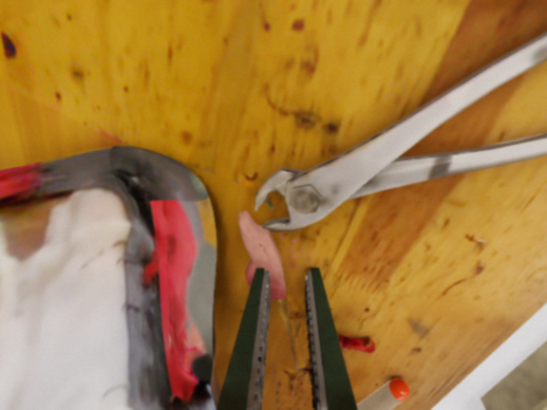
Query: Say how far the silver pliers at (x=370, y=164) is from the small red bar at (x=365, y=346). (Unit: centimeters)
Result: 12.1
Query: Say how far the spot at (x=139, y=157) is from the flat pink scrap at (x=266, y=251). (Unit: centimeters)
Result: 7.8
Query: Say how far the spot at (x=162, y=341) is from the spot at (x=169, y=406). (Unit: centimeters)
Result: 3.0
Query: Say how far the spot at (x=102, y=330) is from the spot at (x=156, y=400). (Unit: centimeters)
Result: 4.2
Query: Say how far the spot at (x=185, y=269) is from the spot at (x=149, y=400). (Unit: centimeters)
Result: 6.3
Query: In this image, which is closer: the small red bar at (x=365, y=346) or the silver pliers at (x=370, y=164)?
Result: silver pliers
